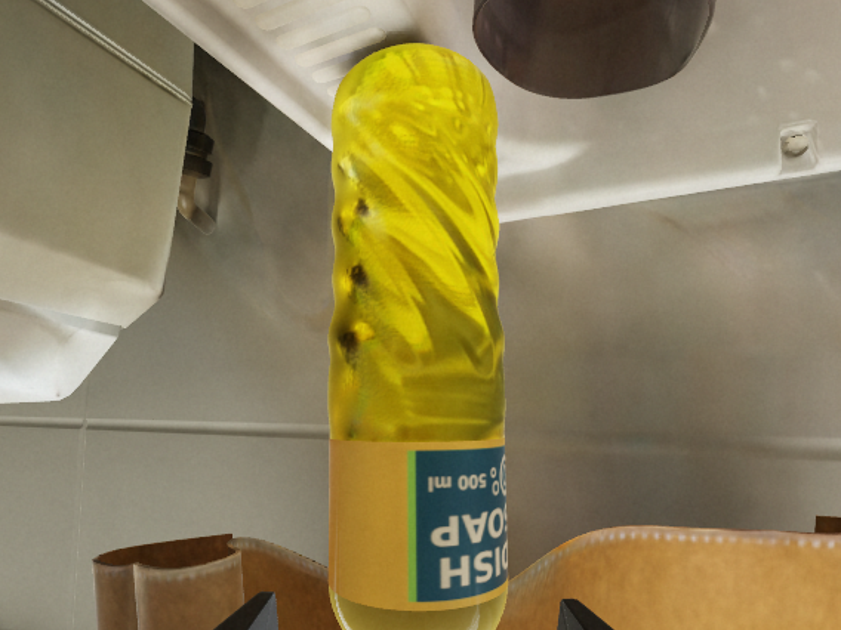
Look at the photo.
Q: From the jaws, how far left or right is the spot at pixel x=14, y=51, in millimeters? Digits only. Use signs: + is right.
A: -170
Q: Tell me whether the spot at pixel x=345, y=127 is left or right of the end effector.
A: left
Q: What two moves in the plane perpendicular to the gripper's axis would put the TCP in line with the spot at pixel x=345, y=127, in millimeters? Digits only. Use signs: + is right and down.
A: -25, -102
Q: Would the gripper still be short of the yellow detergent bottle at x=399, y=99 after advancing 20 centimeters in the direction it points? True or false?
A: false
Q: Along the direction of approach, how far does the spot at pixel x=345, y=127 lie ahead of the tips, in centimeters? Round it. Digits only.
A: 11
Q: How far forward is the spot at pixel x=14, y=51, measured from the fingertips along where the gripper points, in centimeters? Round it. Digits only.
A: 16
